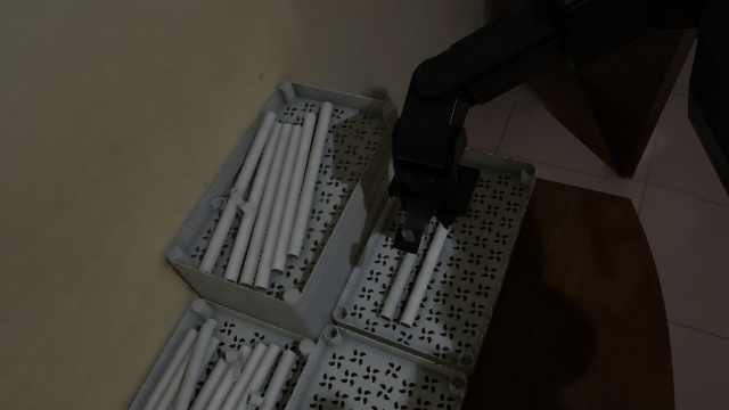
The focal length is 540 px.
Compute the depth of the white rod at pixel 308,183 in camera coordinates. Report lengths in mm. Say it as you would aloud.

Seven hundred forty-five millimetres

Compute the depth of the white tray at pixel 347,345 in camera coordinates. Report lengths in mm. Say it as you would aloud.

Seven hundred thirty-seven millimetres

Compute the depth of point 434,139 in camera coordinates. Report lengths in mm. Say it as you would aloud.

Five hundred seventy-two millimetres

